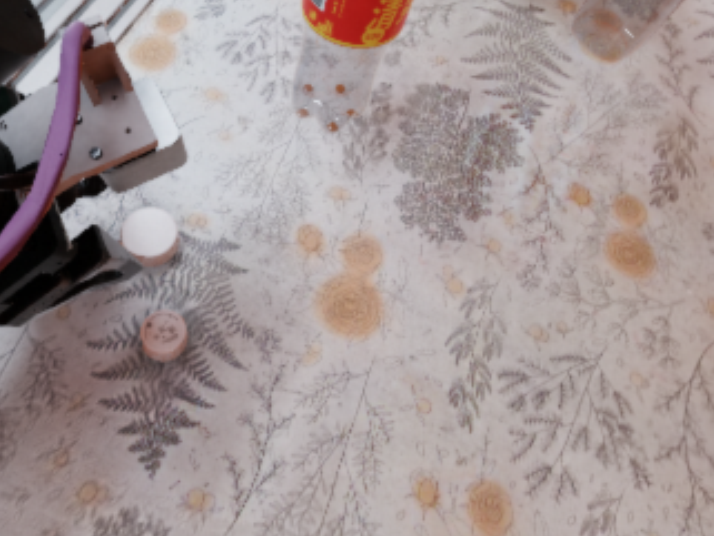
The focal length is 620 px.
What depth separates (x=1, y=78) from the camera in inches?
7.30

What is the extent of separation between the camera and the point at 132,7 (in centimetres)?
48.4

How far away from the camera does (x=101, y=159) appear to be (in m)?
0.25

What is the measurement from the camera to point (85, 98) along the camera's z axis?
0.854ft

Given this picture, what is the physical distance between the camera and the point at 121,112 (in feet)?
0.85

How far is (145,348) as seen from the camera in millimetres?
371

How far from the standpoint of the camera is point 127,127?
0.26 meters

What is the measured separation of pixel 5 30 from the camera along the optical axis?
0.18 metres
